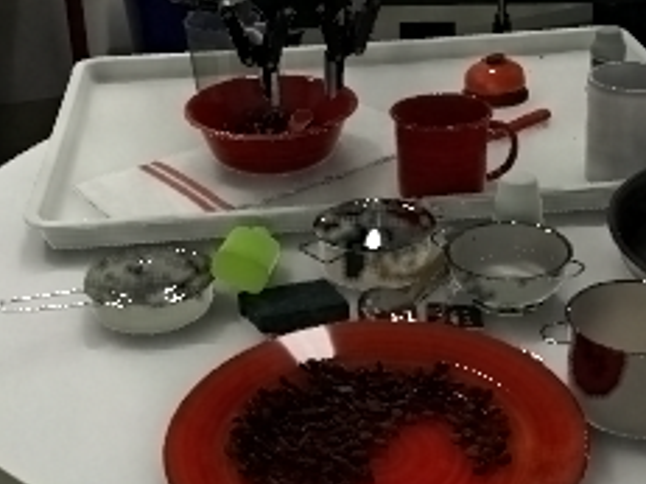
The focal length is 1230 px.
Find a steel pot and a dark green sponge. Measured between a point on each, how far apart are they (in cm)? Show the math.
Steel pot: at (415, 261), depth ≈ 96.0 cm
Dark green sponge: at (292, 297), depth ≈ 92.3 cm
Offset across the image ≈ 9.7 cm
Depth offset = 96.0 − 92.3 = 3.7 cm
Total distance = √(offset across the image² + depth offset²) = √(9.7² + 3.7²) = 10.4 cm
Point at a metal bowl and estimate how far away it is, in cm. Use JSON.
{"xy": [490, 267], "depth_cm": 96.7}
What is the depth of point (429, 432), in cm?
78.5
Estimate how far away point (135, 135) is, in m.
1.26
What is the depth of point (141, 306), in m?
0.89
